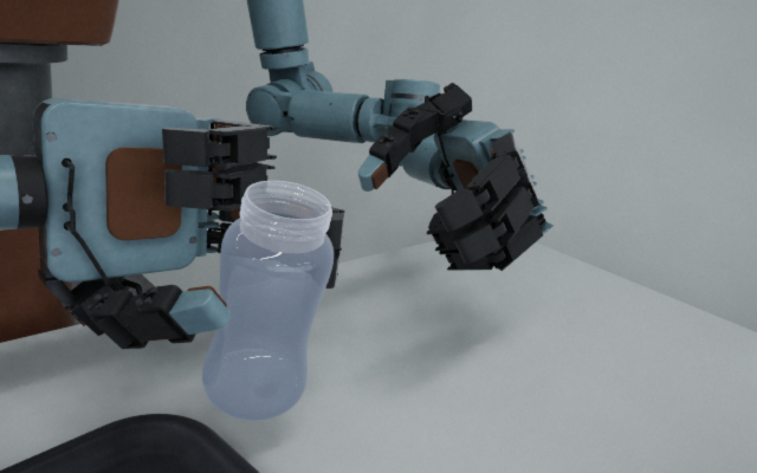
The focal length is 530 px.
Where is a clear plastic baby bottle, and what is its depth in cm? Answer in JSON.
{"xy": [260, 292], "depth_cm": 29.2}
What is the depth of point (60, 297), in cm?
33.5
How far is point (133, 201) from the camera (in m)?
0.331
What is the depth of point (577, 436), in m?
0.433
